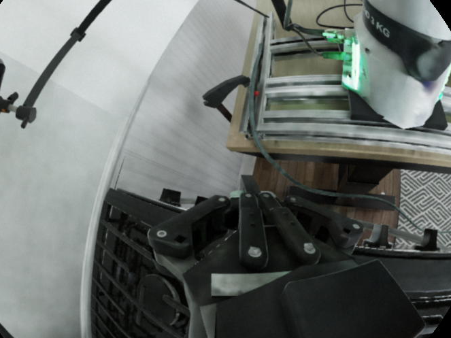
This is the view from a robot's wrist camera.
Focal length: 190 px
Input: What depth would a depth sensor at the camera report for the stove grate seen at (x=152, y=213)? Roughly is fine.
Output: It's 28 cm away.
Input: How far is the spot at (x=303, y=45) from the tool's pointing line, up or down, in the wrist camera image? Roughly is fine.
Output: Target offset 20 cm up.
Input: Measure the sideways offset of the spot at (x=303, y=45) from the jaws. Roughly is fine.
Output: Approximately 15 cm to the right.
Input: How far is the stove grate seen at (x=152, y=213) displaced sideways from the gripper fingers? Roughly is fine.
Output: 13 cm to the left or so.
